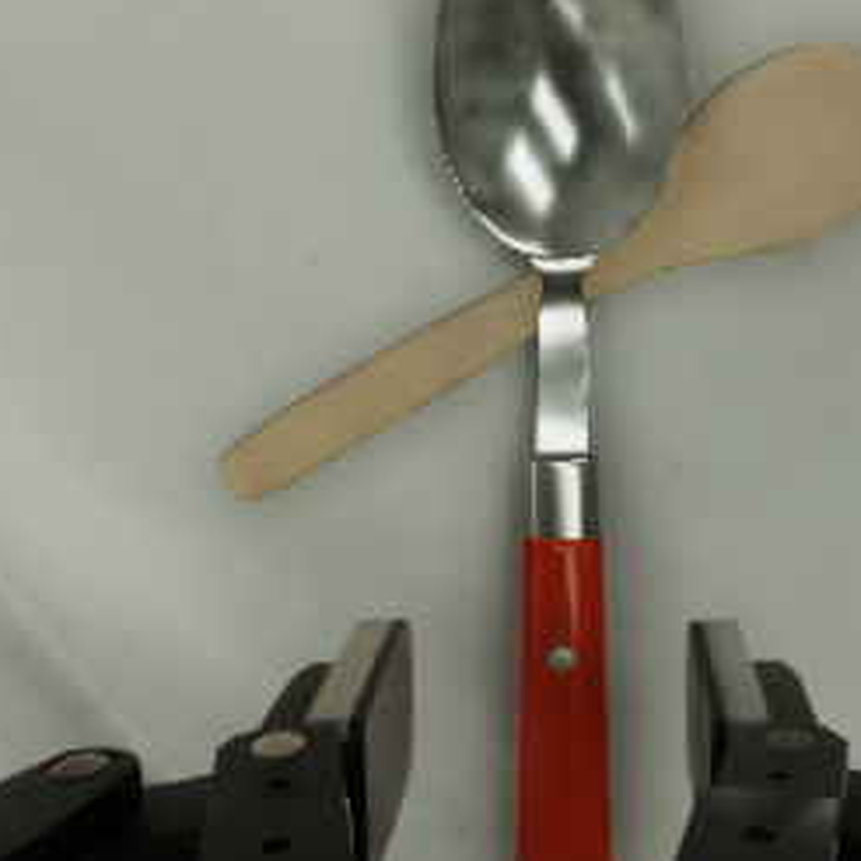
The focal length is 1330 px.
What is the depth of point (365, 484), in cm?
23.0
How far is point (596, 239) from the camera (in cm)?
21.7
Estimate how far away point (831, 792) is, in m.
0.12
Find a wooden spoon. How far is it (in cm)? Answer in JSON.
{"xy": [750, 134], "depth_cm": 21.7}
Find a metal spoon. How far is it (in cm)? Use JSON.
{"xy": [544, 75], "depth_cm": 21.4}
